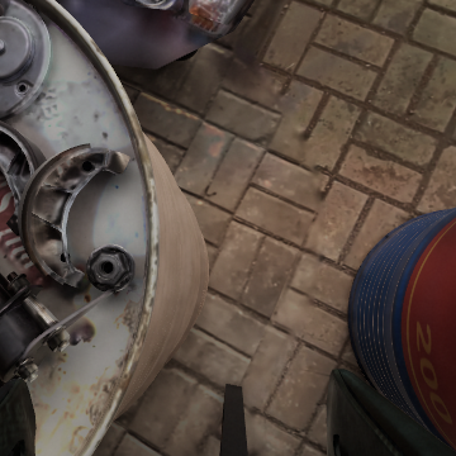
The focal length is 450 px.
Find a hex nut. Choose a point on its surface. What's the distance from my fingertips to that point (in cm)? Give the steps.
Where the fingertips would meet: at (173, 401), depth ≈ 9.5 cm
Hex nut: at (118, 269), depth ≈ 32.9 cm
Forward = object depth − fingertip depth = 32.9 − 9.5 = 23.4 cm
Right of the fingertips ≈ -3.5 cm
Down from the fingertips ≈ -0.6 cm
Distance = √(forward² + right² + down²) = √(23.4² + (-3.5)² + (-0.6)²) = 23.7 cm
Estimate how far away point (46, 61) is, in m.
0.383
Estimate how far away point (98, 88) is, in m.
0.381
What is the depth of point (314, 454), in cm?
112.9
